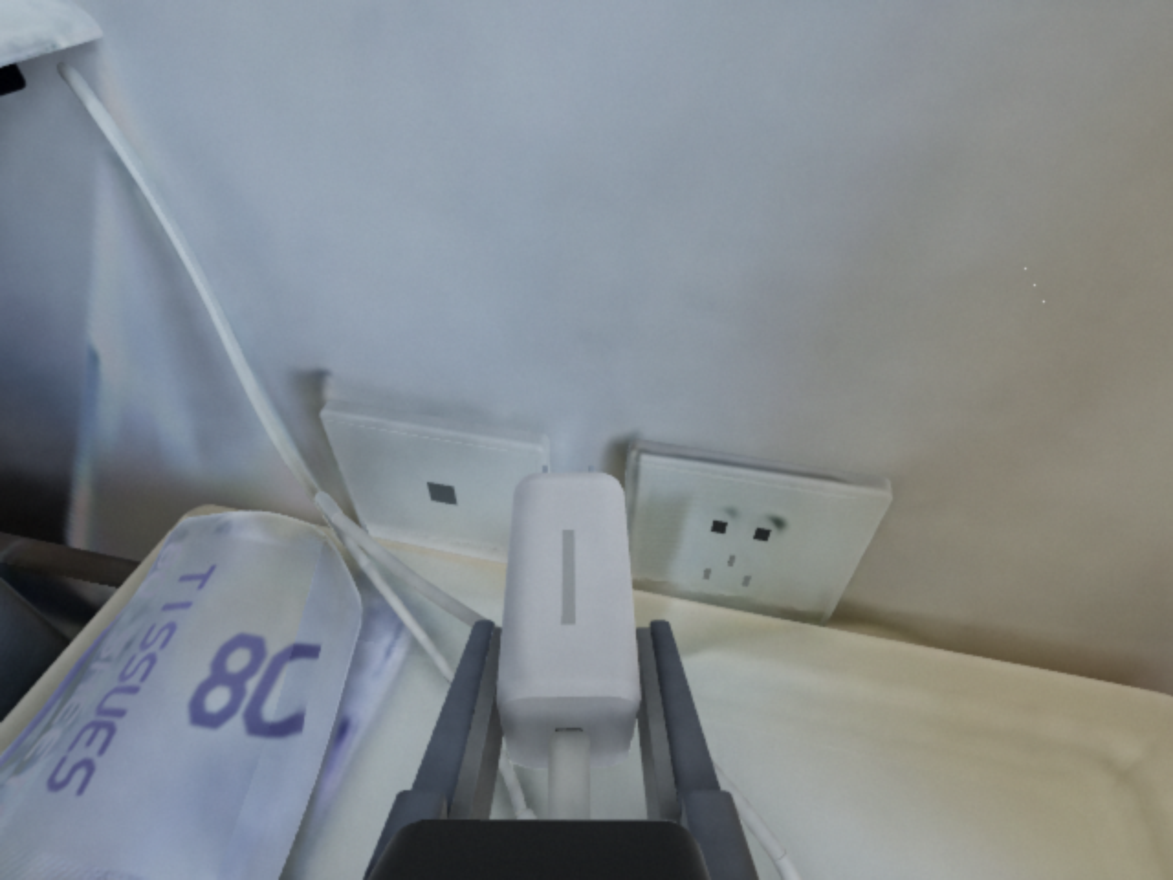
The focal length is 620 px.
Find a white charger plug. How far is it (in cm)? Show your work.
Position in the image: (556, 549)
Edge pixels: (569, 473), (569, 729)
Apparent size = 729 - 473 = 256 px
Actual size: about 5.4 cm
Distance = focal length * actual size / apparent size = 620 * 5.4 / 256 = 13.1 cm
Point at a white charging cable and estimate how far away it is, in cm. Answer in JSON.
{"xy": [338, 517], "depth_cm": 17.5}
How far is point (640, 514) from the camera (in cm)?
22.5
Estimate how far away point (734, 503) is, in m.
0.21
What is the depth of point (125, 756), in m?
0.16
